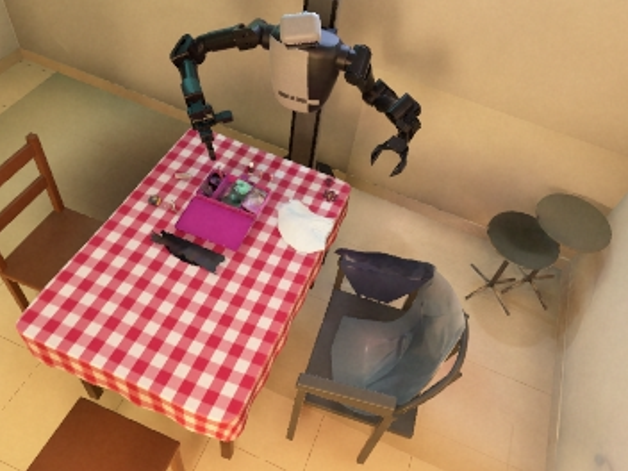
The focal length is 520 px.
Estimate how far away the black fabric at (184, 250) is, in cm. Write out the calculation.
True span ≈ 30.1 cm
Endpoints: (151, 237), (219, 264)
Span in the image = √((219 - 151)² + (264 - 237)²) = 73 px
Distance from the camera = focal length · true span / span in the image = 520 · 30.1 / 73 = 214.4 cm
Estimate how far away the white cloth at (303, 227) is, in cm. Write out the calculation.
True span ≈ 23.4 cm
Endpoints: (278, 215), (326, 239)
Span in the image = √((326 - 278)² + (239 - 215)²) = 54 px
Distance from the camera = focal length · true span / span in the image = 520 · 23.4 / 54 = 225.3 cm
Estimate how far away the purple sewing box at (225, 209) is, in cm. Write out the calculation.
True span ≈ 28.1 cm
Endpoints: (196, 192), (251, 225)
Span in the image = √((251 - 196)² + (225 - 192)²) = 64 px
Distance from the camera = focal length · true span / span in the image = 520 · 28.1 / 64 = 228.3 cm
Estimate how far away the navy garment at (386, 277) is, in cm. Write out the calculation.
True span ≈ 35.4 cm
Endpoints: (341, 268), (420, 285)
Span in the image = √((420 - 341)² + (285 - 268)²) = 81 px
Distance from the camera = focal length · true span / span in the image = 520 · 35.4 / 81 = 227.3 cm
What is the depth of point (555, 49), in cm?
241.0
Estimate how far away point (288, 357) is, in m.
2.685
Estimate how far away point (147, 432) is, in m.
1.938
